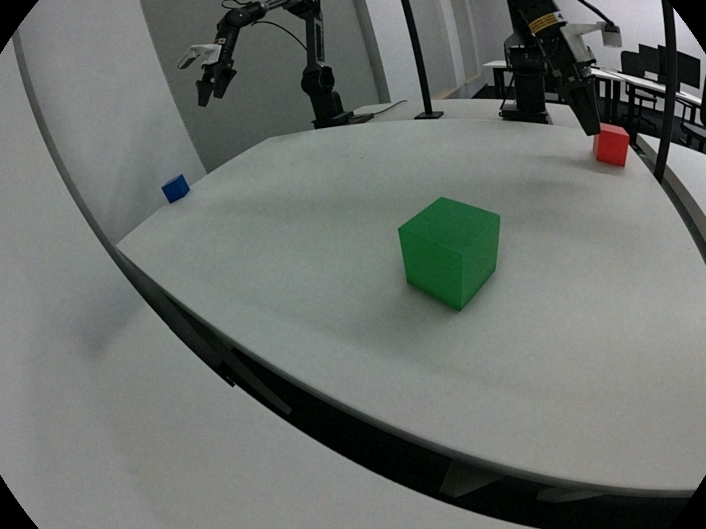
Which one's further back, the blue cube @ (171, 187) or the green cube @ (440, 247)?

the blue cube

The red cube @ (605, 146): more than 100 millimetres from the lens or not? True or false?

true

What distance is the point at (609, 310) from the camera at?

138 millimetres

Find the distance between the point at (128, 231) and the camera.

671 millimetres

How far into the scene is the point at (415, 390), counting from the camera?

146 millimetres

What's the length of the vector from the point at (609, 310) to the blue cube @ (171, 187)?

809 millimetres

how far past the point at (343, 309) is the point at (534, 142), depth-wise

160 millimetres

